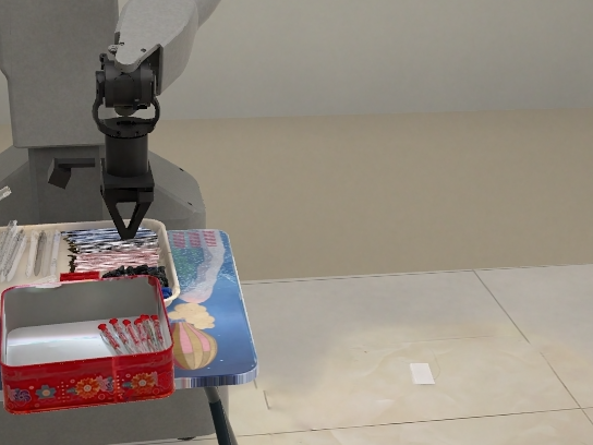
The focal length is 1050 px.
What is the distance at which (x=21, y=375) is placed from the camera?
3.647 feet

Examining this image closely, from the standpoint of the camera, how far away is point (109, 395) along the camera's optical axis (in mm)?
1146

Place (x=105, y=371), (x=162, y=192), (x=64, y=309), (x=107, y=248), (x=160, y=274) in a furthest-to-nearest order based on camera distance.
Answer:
(x=162, y=192)
(x=107, y=248)
(x=160, y=274)
(x=64, y=309)
(x=105, y=371)

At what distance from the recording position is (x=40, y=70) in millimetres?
1606

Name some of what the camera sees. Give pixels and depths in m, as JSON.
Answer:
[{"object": "red tin box", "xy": [48, 328], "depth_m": 1.294}]

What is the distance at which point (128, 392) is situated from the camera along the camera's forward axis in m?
1.150

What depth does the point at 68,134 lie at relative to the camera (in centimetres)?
165.4

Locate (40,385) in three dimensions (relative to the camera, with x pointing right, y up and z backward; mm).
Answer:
(-274, -175, -1121)

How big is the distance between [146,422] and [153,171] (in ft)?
1.578

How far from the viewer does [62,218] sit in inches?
67.98

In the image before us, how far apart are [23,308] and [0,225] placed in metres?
0.625

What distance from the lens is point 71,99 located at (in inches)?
64.30

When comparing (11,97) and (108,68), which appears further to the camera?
(11,97)

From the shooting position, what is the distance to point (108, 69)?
1332 mm

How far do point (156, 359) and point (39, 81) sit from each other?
643 millimetres

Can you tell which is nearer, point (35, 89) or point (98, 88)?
point (98, 88)

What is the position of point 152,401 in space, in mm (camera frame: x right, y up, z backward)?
(-242, -300, -1753)

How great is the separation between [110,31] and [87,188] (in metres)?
0.268
